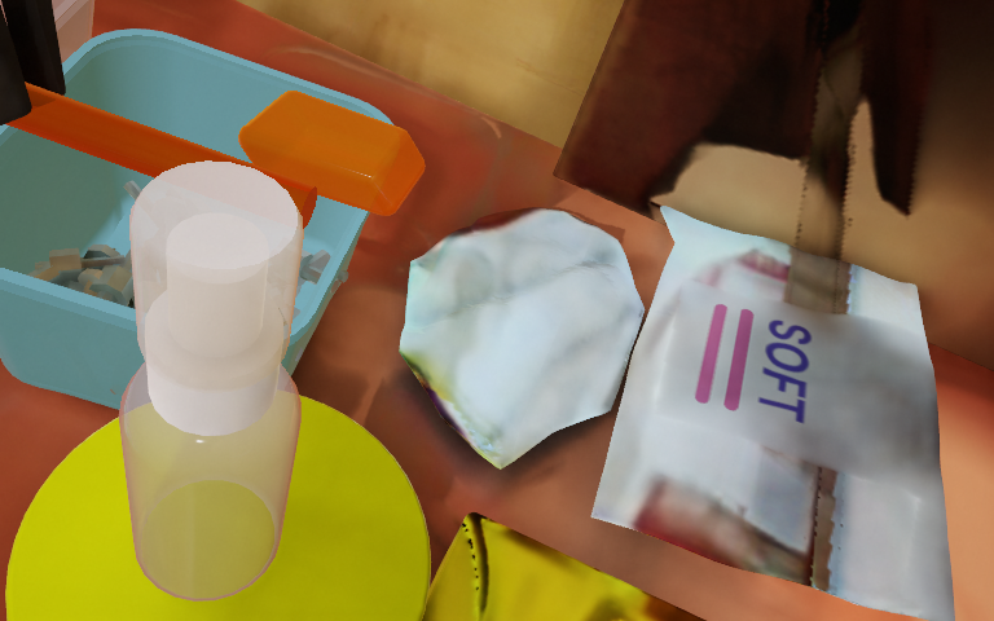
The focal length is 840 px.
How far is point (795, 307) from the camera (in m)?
0.327
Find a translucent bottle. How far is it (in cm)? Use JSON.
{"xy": [189, 550], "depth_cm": 15.8}
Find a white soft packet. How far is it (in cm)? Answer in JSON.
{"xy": [823, 457], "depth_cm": 26.4}
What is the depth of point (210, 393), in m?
0.129
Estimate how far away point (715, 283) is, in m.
0.327
